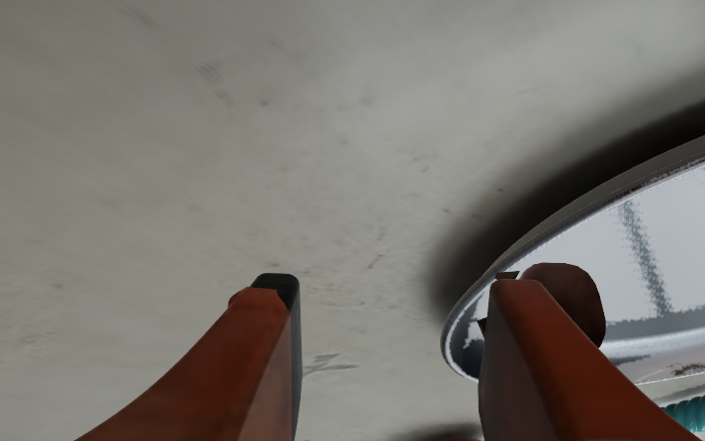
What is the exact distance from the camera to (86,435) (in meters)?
0.079

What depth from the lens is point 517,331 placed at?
10.3 centimetres

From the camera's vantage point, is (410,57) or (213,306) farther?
(213,306)

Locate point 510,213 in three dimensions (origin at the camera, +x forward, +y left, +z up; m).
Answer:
(0.253, -0.051, 0.002)

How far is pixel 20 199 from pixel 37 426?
0.214 m

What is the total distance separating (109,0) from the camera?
0.147 m

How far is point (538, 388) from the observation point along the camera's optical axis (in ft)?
0.301

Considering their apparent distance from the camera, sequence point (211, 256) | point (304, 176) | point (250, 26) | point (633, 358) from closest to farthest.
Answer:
point (250, 26), point (304, 176), point (211, 256), point (633, 358)

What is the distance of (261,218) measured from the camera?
230mm

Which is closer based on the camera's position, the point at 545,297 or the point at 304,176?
the point at 545,297

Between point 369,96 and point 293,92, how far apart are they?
1.9 centimetres

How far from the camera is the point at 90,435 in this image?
79 mm

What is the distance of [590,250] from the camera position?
0.937 feet

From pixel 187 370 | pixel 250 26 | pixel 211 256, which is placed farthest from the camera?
pixel 211 256

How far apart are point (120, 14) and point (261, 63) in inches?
1.25

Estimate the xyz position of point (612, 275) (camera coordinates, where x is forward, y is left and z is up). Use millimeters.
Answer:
(312, -104, -22)

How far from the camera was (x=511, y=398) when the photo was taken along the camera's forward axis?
0.346 feet

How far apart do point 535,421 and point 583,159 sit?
15.0 cm

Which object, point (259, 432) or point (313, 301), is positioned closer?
point (259, 432)

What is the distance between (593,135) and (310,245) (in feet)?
0.305

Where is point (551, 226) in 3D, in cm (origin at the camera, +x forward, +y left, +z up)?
(22.7, -5.8, -0.2)

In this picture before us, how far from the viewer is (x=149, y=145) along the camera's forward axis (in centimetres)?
19.0

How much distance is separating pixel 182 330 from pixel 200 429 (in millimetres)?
224
